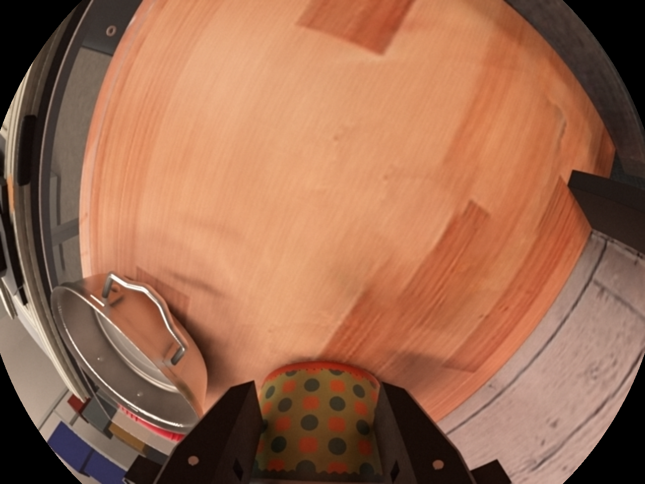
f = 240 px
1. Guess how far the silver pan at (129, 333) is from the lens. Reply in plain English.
Estimated at 62mm.
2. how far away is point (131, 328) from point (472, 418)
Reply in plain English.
It's about 196mm.
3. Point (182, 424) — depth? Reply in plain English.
Maybe 94mm.
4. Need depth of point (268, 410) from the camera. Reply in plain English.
78mm or so.
